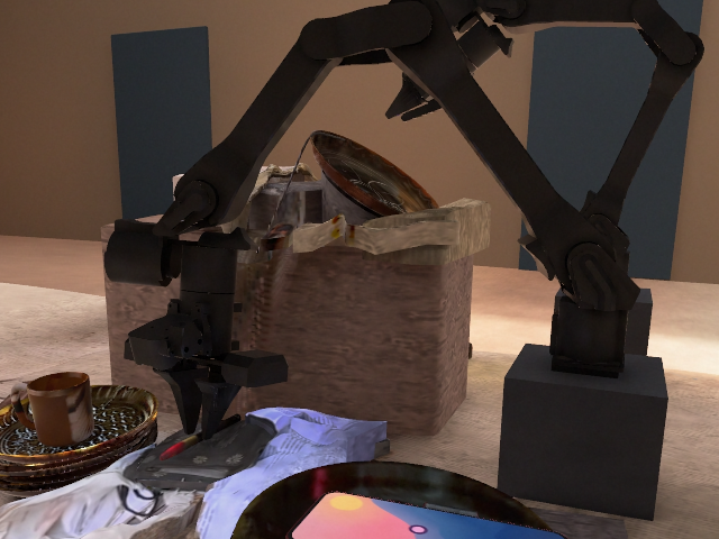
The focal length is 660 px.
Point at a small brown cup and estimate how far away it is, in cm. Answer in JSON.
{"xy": [71, 409], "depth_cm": 69.4}
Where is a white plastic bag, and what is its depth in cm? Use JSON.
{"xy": [102, 521], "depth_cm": 60.3}
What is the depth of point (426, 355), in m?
0.79
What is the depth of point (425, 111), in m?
1.17
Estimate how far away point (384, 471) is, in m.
0.47
